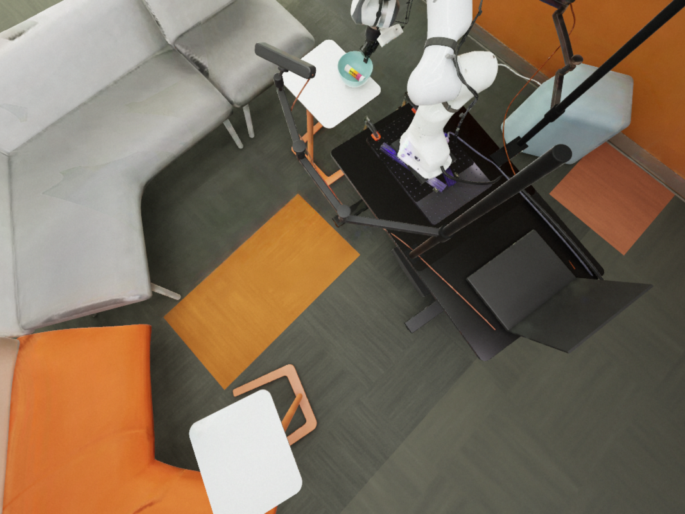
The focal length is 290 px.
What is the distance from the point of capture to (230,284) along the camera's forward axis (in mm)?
1866

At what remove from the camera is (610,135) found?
5.965ft

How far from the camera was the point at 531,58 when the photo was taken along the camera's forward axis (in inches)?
84.32

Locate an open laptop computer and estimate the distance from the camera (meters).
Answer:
(546, 317), 1.044 meters

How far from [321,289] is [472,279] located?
0.999 meters

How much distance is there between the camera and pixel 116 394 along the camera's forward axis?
4.199 ft

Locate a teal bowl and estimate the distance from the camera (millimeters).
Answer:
[357, 61], 1458 millimeters

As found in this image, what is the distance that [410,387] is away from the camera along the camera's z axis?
5.922 feet

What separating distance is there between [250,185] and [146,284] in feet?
3.029

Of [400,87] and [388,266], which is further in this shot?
[400,87]

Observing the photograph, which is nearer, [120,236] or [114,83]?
[120,236]

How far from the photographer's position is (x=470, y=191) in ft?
3.930

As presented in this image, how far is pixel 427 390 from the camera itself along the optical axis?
5.927 feet

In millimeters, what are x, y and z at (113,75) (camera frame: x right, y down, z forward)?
(-1348, -1068, 1632)

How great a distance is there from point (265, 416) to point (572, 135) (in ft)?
7.673

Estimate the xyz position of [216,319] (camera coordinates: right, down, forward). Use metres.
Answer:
(-0.812, 0.399, 1.822)

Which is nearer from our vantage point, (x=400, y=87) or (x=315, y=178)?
(x=315, y=178)

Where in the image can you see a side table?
(221, 441)

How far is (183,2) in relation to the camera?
1601 mm

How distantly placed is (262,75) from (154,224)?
120.2 cm
